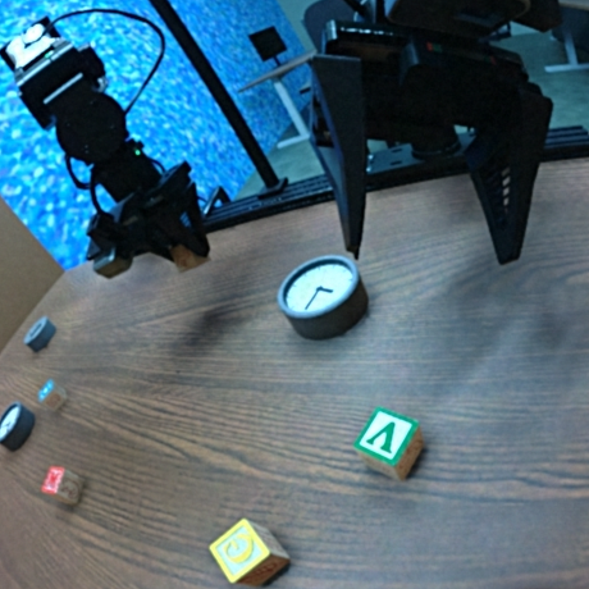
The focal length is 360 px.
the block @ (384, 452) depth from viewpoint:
180 mm
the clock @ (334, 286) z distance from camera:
307 mm
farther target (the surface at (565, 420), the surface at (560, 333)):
the surface at (560, 333)
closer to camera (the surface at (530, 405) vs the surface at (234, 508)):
the surface at (530, 405)
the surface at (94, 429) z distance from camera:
343 mm
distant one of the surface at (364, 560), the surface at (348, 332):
the surface at (348, 332)
